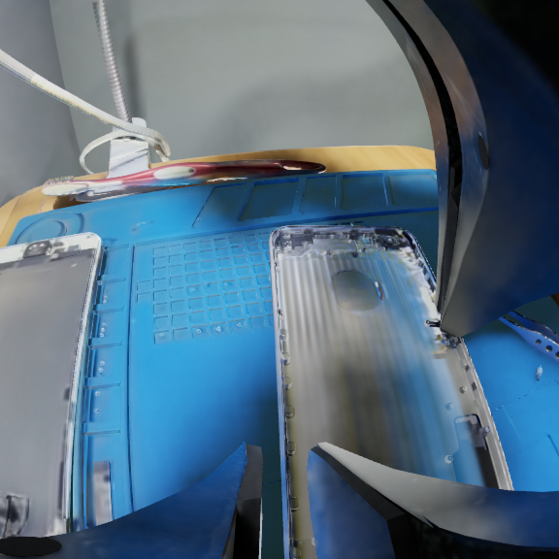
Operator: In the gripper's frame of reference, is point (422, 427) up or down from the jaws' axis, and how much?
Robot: For the arm to point straight at point (422, 427), its up/down shift in gripper coordinates is 21 millimetres down.
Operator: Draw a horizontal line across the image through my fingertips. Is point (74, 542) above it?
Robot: No.
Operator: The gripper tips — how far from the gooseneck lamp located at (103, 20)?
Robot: Around 248 millimetres to the gooseneck lamp located at (103, 20).
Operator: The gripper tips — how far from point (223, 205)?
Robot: Around 151 millimetres to point (223, 205).
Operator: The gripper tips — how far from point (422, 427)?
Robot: Around 58 millimetres to point (422, 427).
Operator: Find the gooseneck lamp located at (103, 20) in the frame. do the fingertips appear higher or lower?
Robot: In the frame, the fingertips appear lower than the gooseneck lamp located at (103, 20).
